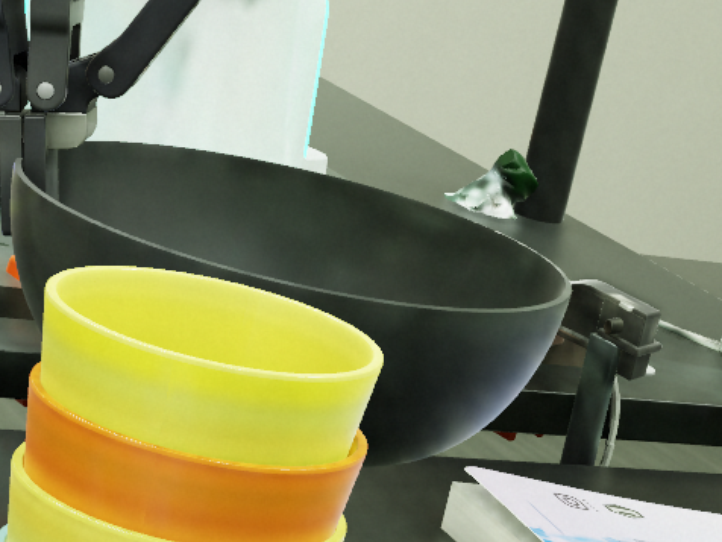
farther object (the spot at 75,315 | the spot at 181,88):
spot at 181,88
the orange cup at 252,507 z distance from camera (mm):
590
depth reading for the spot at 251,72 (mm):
1190
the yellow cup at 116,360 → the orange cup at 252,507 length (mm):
43
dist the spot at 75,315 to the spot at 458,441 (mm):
241
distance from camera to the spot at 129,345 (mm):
581
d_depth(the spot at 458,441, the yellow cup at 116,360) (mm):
227
